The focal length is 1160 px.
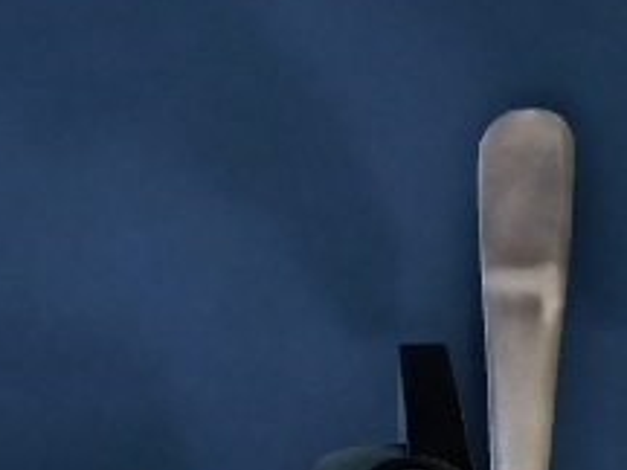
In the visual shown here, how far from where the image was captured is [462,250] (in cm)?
17.8

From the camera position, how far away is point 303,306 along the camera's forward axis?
18.1 centimetres

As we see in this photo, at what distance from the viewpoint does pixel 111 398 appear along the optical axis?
0.188 m

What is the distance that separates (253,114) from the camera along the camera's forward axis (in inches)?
6.66

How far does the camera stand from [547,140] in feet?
0.554

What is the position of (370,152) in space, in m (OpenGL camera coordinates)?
(0.008, 0.012, -0.171)

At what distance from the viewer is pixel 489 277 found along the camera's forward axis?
0.572 feet

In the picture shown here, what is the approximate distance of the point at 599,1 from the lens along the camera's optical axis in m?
0.163

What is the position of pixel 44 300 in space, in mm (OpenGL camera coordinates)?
(-41, -10, -181)

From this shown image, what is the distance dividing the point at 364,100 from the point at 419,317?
1.44 inches

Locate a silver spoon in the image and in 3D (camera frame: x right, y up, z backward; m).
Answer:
(523, 303), at (0.032, -0.010, -0.175)

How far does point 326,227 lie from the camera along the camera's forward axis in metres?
0.176
